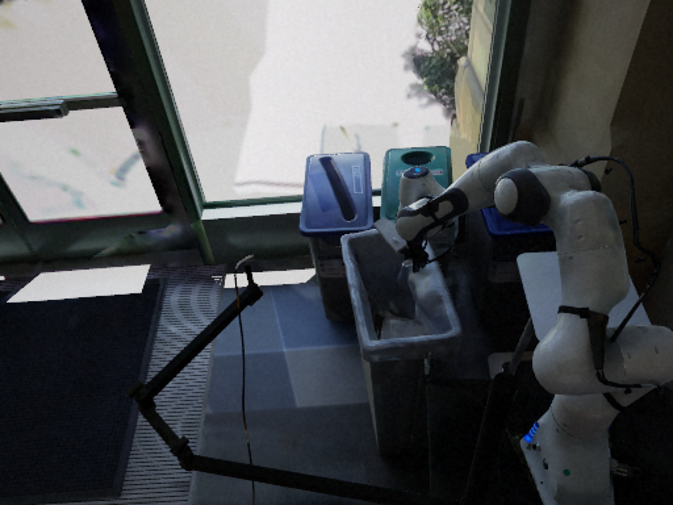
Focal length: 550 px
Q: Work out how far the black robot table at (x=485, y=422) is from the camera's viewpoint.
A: Around 0.63 m.
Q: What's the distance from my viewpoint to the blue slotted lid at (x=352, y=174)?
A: About 2.25 m from the camera.
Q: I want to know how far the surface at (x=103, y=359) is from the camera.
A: It's roughly 2.50 m from the lens.
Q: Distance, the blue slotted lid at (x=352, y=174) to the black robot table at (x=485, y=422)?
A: Roughly 1.70 m in a straight line.
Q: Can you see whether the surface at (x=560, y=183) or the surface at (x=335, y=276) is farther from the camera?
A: The surface at (x=335, y=276) is farther.
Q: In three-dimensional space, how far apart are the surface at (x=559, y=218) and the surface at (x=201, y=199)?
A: I get 2.05 m.
